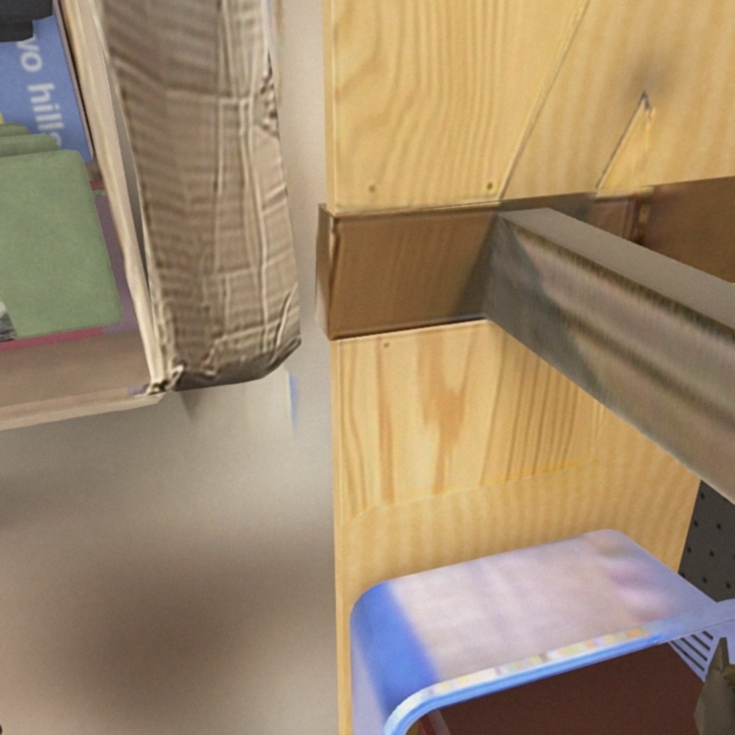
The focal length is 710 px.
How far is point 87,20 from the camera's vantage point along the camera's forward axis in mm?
358

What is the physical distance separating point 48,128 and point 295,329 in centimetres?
18.9

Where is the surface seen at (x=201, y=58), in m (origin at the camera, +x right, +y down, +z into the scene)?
(-0.087, -0.162, 0.374)

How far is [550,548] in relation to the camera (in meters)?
0.48

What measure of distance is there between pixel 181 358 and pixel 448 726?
265mm

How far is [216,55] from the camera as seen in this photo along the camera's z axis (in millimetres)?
382

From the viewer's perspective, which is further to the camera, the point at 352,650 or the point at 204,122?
the point at 352,650

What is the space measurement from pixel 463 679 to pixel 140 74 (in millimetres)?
339

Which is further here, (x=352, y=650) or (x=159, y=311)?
(x=352, y=650)

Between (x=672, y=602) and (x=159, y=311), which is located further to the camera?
(x=672, y=602)

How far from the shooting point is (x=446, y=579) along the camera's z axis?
1.479 ft

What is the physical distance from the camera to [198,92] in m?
0.38

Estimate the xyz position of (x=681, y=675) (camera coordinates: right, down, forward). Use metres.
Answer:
(0.198, 0.194, 0.449)

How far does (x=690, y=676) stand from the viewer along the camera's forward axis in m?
0.45

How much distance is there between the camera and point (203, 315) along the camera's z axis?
0.41m

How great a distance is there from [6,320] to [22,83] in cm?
12.9

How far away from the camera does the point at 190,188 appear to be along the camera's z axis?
1.258 feet
